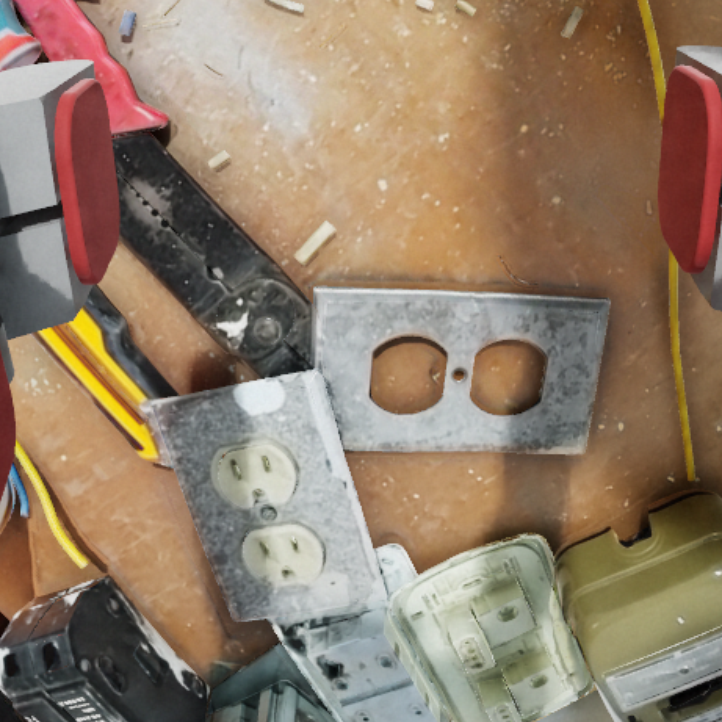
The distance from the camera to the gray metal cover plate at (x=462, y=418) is 0.316m.
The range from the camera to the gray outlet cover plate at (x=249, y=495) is 0.311m.
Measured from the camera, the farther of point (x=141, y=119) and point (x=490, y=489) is point (x=490, y=489).
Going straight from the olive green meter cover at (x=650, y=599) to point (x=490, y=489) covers 0.084m.
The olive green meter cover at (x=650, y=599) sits 0.295m from the camera.
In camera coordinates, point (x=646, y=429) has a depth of 0.323m.
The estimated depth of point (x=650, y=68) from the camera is 0.265m.
